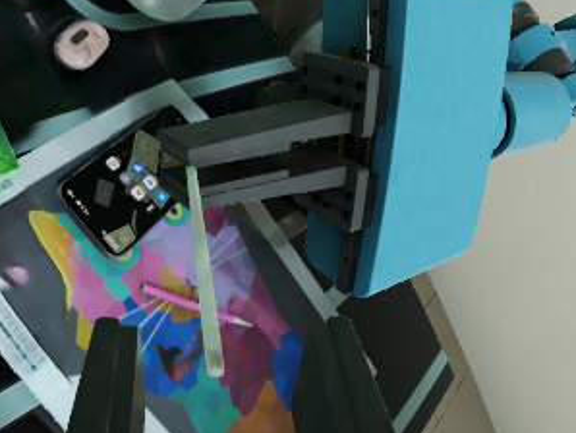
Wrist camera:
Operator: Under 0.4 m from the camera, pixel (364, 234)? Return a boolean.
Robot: true
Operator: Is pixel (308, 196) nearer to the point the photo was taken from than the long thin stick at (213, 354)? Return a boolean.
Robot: false
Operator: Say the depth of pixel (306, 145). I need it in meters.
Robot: around 0.226 m
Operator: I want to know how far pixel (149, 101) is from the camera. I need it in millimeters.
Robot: around 491 mm
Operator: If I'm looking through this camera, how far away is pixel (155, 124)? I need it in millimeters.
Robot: around 474 mm
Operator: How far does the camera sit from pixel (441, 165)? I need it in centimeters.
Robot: around 23.0 cm
